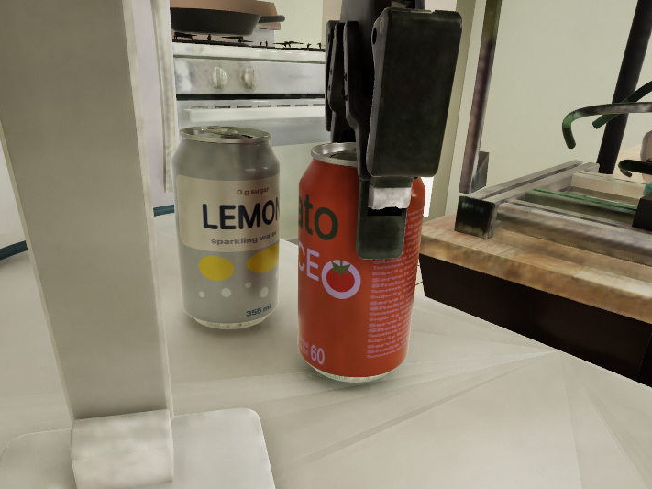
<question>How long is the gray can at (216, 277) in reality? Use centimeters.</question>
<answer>roughly 12.6 centimetres</answer>
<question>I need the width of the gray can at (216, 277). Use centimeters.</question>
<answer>roughly 6.4 centimetres</answer>
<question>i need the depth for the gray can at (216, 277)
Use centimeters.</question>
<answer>roughly 32.0 centimetres</answer>
